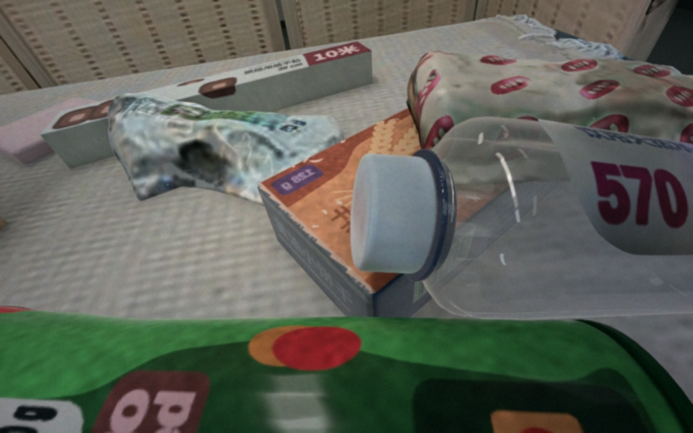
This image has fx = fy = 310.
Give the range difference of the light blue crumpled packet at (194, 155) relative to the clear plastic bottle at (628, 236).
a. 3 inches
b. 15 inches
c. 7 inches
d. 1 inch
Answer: c
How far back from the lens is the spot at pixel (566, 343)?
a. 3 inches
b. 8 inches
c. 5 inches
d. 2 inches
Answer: a
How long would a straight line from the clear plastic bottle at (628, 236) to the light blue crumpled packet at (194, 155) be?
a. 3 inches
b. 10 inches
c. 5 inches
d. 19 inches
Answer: b
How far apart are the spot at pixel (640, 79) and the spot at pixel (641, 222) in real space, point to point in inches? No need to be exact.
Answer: 5 inches.
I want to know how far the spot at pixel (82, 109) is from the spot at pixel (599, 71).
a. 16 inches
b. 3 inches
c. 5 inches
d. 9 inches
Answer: a
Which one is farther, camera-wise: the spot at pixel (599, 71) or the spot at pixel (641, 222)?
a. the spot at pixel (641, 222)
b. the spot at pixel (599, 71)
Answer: b
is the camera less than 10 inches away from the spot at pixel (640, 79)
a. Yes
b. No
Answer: a
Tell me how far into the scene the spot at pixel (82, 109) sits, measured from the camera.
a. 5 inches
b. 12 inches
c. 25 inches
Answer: b
